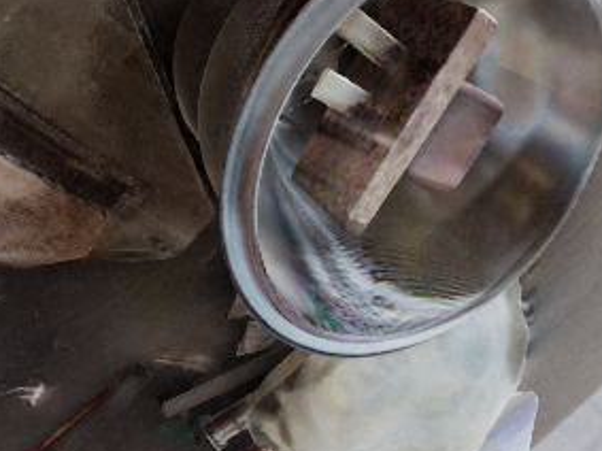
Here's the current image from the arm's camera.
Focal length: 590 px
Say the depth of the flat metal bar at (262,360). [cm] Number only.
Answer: 31.1
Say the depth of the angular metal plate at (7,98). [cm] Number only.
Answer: 17.0
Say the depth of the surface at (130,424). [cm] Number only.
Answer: 30.6
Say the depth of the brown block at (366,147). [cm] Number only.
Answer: 16.4
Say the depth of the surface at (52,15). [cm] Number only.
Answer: 16.6
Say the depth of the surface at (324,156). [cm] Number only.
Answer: 17.7
